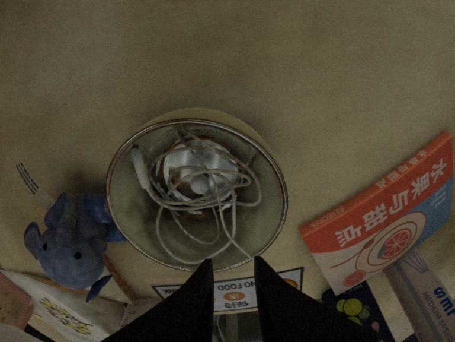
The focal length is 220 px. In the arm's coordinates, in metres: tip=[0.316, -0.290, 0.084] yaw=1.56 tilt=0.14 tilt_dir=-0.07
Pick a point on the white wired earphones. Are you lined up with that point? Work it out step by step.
White wired earphones: pixel (142, 171)
Where the gripper would land: (230, 189)
Gap right in the image ≈ -0.052 m
Gap up in the image ≈ 0.038 m
Image right, in the arm's axes = (cos(yaw), sin(yaw)) = (cos(1.56), sin(1.56)) = (0.011, 1.000)
Image up, in the arm's axes = (-sin(yaw), cos(yaw)) = (-1.000, 0.011)
Move = gap right · image right + gap up · image up = -0.052 · (0.011, 1.000) + 0.038 · (-1.000, 0.011) = (-0.039, -0.052) m
Goal = tip + move = (0.316, -0.290) + (-0.039, -0.052) = (0.277, -0.342) m
Distance to move = √((-0.039)² + (-0.052)²) = 0.065 m
Lined up (within 0.02 m)? 0.065 ≥ 0.02, so no
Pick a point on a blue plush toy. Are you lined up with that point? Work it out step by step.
Blue plush toy: pixel (60, 257)
Where the gripper would land: (230, 189)
Gap right in the image ≈ -0.138 m
Gap up in the image ≈ -0.020 m
Image right, in the arm's axes = (cos(yaw), sin(yaw)) = (cos(1.56), sin(1.56)) = (0.011, 1.000)
Image up, in the arm's axes = (-sin(yaw), cos(yaw)) = (-1.000, 0.011)
Move = gap right · image right + gap up · image up = -0.138 · (0.011, 1.000) + (-0.020) · (-1.000, 0.011) = (0.018, -0.138) m
Goal = tip + move = (0.316, -0.290) + (0.018, -0.138) = (0.334, -0.428) m
Distance to move = √(0.018² + (-0.138)²) = 0.139 m
Lined up (within 0.02 m)? 0.139 ≥ 0.02, so no
